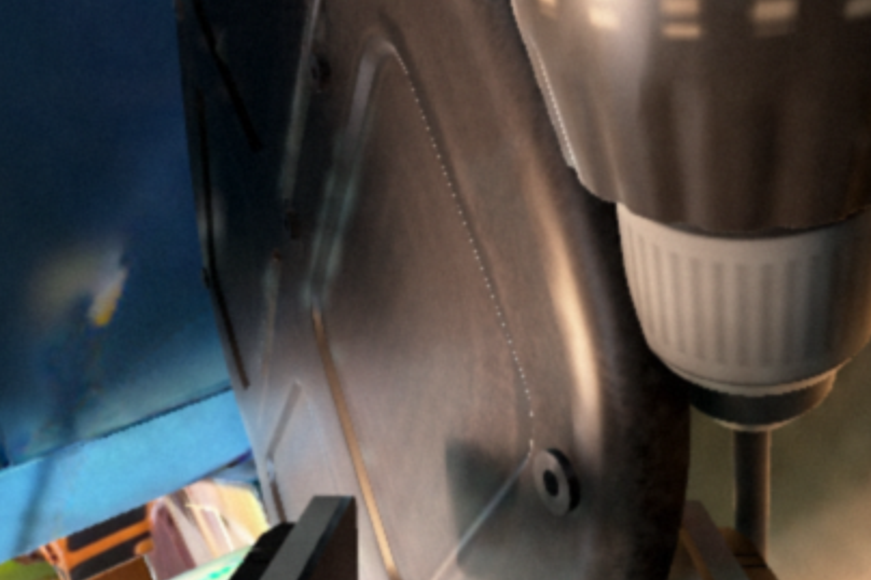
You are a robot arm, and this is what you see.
Input: How far should the hand move laterally to line up with the point at (242, 223)? Reply in plain English.
Output: 9 cm to the left.
Input: Starting from the current fingertip position, how should the arm move in the gripper frame to reach the point at (382, 246)? Reply in plain English.
Output: You'd move 2 cm to the left, 5 cm up and 3 cm forward.
Input: Using the camera on the wrist, should the hand be nudged up or down to point right at the point at (242, 223)? Reply in plain English.
Output: Up, in the image.
Input: What's the approach-axis offset to the point at (242, 223) from the fingertips? Reply in plain English.
Output: About 15 cm, forward only.
